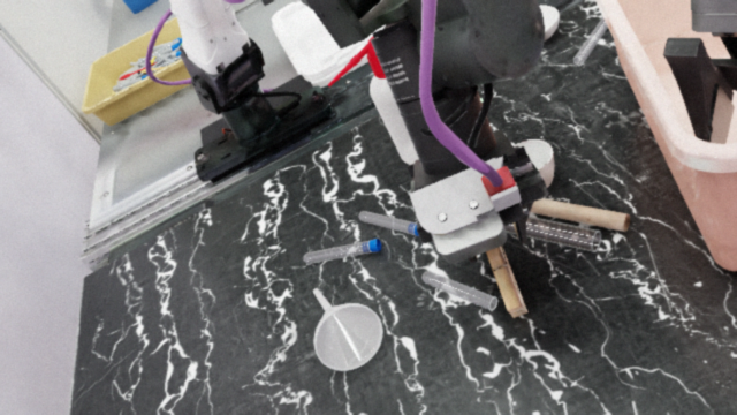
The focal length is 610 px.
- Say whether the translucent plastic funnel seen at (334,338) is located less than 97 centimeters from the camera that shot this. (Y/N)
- Y
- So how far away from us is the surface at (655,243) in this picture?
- Looks like 49.4 centimeters.
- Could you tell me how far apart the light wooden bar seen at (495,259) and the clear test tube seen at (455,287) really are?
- Estimated: 4.3 centimeters.
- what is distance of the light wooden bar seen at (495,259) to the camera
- I'd estimate 51.5 centimeters.
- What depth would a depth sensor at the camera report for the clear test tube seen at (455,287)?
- The depth is 52.9 centimeters.
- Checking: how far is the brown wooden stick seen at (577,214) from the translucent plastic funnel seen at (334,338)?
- Somewhere around 23.7 centimeters.
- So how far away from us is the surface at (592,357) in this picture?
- About 45.1 centimeters.
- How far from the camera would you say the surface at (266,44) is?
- Roughly 106.9 centimeters from the viewpoint.
